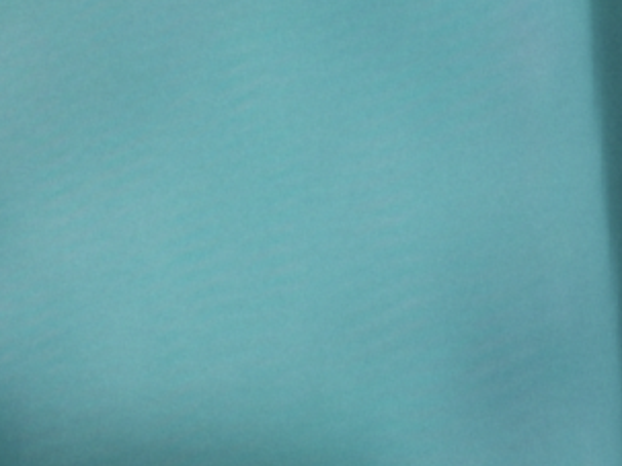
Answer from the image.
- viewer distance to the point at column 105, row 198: 10.3 cm
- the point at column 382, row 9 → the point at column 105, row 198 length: 2.6 cm
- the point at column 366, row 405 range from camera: 10.1 cm
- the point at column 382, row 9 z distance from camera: 9.6 cm
